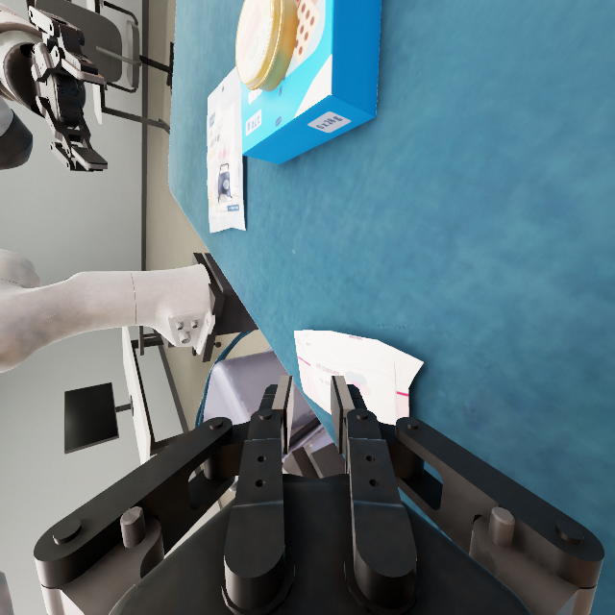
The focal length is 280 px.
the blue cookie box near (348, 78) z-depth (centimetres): 22.7
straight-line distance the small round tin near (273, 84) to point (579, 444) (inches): 14.3
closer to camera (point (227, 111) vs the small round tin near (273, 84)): small round tin near (273, 84)
